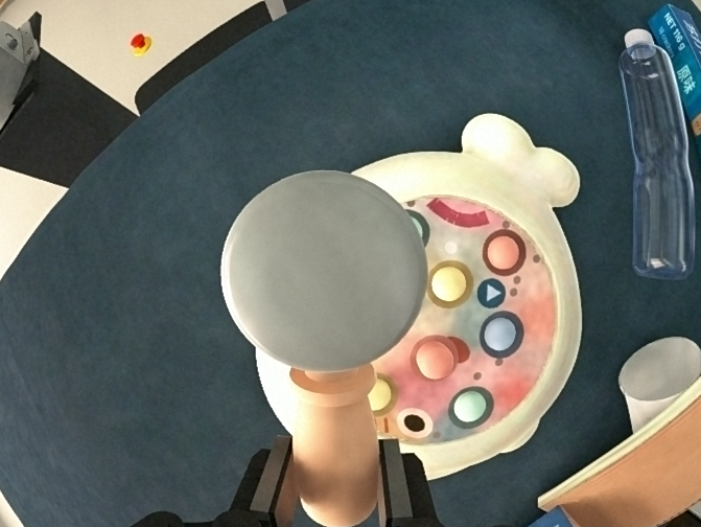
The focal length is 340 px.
As the crow flies, the hammer seen at (321, 298) to the clear plastic bottle seen at (660, 159) is 27.8 cm.
As the crow flies, the brown spiral notebook seen at (638, 495) to the blue cookie box seen at (697, 93) is 39.0 cm.
As the crow flies, the spot at pixel (74, 108) to the spot at pixel (529, 147) is 59.2 cm.
As the crow flies, the spot at pixel (237, 24) to the spot at pixel (559, 377) is 116.6 cm.
As the crow flies, the spot at pixel (431, 398) to the spot at pixel (442, 198) is 10.9 cm.
Ranking the blue cookie box seen at (697, 93) and the brown spiral notebook seen at (638, 495) by depth, the farther comes out as the blue cookie box.
